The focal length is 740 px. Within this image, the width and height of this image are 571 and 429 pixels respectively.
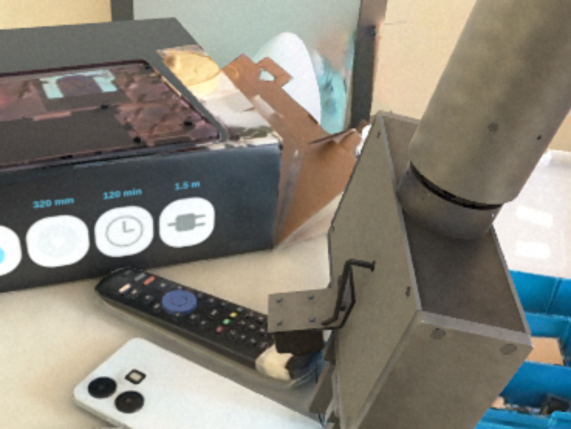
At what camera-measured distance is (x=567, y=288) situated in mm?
592

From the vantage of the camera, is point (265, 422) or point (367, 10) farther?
point (367, 10)

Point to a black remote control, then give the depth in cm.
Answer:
(138, 296), 57.0 cm

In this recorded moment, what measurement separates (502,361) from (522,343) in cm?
1.1

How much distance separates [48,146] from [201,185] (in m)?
0.134

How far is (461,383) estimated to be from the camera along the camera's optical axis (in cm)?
28.0

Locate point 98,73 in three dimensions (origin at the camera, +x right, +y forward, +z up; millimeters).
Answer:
(-179, 702, 135)

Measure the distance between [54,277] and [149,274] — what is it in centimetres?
8.2

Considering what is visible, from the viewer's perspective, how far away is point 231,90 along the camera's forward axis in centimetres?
70.1

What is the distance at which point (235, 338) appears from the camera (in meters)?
0.531

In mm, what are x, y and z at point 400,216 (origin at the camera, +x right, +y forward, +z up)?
(47, 309, -1)

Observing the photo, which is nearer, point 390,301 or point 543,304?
point 390,301

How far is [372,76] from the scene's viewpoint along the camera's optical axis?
157.6cm

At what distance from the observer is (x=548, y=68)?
0.260 meters

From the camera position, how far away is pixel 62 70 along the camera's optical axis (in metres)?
0.707

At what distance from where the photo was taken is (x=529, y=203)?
682 mm

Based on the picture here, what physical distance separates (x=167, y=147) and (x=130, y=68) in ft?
0.715

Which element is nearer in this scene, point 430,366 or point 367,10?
point 430,366

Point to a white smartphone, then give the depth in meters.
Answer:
(133, 391), 0.496 meters
